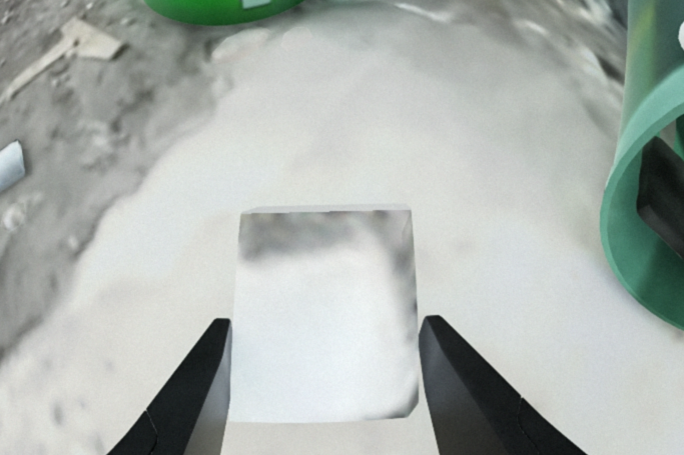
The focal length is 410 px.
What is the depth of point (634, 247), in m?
0.170
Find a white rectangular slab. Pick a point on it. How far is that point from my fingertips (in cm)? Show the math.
Where the fingertips would meet: at (321, 331), depth ≈ 10.4 cm
White rectangular slab: at (305, 306), depth ≈ 9.7 cm
Forward = object depth - fingertip depth = 9.7 - 10.4 = -0.7 cm
Right of the fingertips ≈ -0.5 cm
Down from the fingertips ≈ -0.8 cm
Straight-line distance = √(forward² + right² + down²) = √((-0.7)² + (-0.5)² + (-0.8)²) = 1.2 cm
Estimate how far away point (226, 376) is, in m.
0.091
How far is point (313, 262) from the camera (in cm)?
9.8
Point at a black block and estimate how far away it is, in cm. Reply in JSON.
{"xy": [672, 184], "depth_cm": 15.8}
